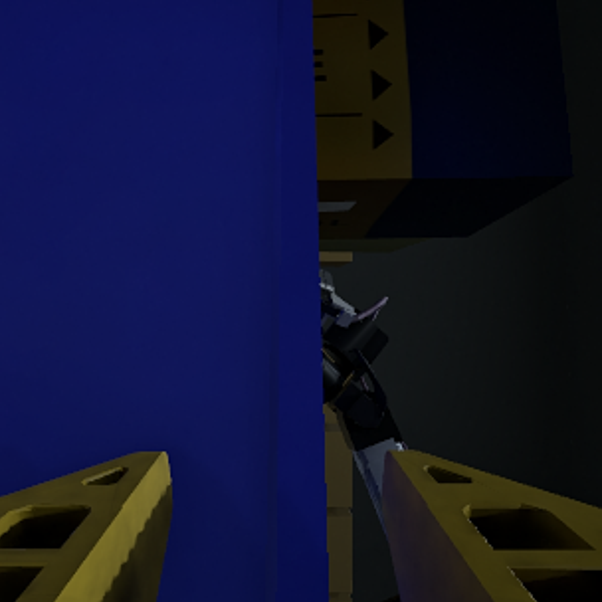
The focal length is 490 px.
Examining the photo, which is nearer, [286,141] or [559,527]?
[559,527]

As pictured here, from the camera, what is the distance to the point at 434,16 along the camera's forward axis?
4.036ft

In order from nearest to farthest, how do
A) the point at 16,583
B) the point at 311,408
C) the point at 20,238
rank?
the point at 16,583, the point at 311,408, the point at 20,238

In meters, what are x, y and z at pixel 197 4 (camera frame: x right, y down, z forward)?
(-0.043, -0.123, 0.191)

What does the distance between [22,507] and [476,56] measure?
55.80 inches

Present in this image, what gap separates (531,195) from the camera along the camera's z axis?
4.515ft

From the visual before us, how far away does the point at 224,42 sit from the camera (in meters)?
0.18

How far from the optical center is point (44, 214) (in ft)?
0.49

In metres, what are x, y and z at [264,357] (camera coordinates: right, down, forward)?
(-0.010, 0.015, 0.132)

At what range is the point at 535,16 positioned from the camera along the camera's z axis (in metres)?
1.24

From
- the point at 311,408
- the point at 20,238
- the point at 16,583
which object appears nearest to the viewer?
the point at 16,583

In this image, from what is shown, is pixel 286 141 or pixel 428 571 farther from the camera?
pixel 286 141

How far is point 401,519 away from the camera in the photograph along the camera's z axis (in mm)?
82

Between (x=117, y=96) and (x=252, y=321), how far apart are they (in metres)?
0.10

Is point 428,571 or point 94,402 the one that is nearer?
point 428,571

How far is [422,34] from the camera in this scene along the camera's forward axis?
4.027 ft

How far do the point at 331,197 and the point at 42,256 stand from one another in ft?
4.03

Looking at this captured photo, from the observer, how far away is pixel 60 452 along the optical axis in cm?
12.1

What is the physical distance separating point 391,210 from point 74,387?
4.673 feet

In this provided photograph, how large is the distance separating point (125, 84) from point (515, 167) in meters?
1.24

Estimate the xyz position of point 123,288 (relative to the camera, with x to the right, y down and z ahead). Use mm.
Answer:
(-52, -4, 139)

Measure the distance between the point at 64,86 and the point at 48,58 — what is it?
0.059 feet

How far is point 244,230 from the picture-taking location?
14.8 centimetres
